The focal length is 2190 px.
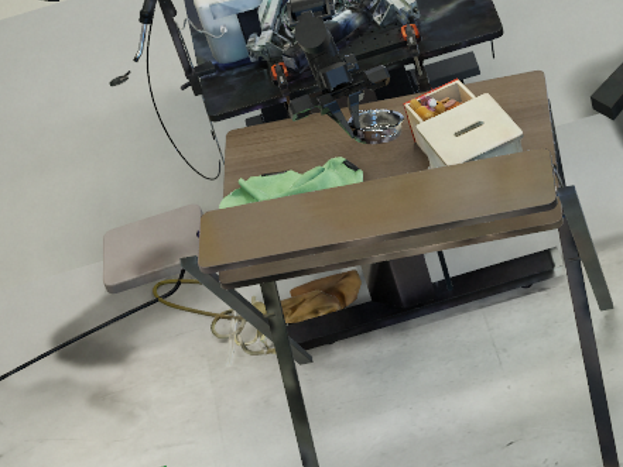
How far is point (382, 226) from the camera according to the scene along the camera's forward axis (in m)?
3.742

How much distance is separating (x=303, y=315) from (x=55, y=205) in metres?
0.860

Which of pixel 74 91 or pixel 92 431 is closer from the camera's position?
pixel 92 431

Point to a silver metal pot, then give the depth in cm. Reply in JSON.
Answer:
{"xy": [373, 124], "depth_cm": 396.0}

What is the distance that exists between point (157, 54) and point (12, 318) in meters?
0.989

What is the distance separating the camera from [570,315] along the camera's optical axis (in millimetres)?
4684

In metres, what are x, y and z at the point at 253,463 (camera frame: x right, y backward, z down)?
(-0.121, -4.576, 0.481)

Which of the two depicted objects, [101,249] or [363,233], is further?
[101,249]

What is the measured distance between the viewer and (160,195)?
532.5cm

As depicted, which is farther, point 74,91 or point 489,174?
point 74,91

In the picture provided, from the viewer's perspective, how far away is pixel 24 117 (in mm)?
5701

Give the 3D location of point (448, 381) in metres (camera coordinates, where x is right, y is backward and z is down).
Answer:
(0.290, -4.621, 0.313)

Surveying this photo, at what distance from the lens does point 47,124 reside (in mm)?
5654

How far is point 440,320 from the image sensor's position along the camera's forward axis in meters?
4.766

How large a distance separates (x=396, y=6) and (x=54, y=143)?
60.81 inches

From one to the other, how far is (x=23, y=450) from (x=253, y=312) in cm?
82.0

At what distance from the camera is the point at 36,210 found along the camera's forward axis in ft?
17.697

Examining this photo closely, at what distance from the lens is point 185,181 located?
17.531 feet
